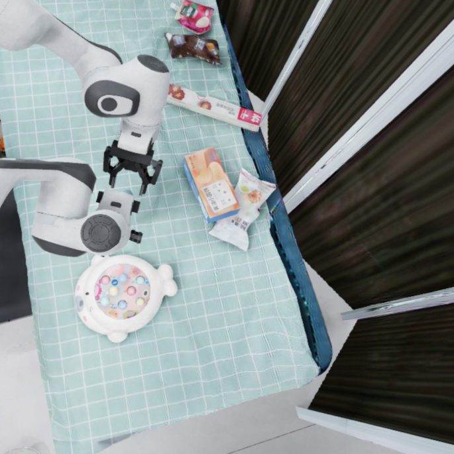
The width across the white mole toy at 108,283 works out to 0.21 meters.
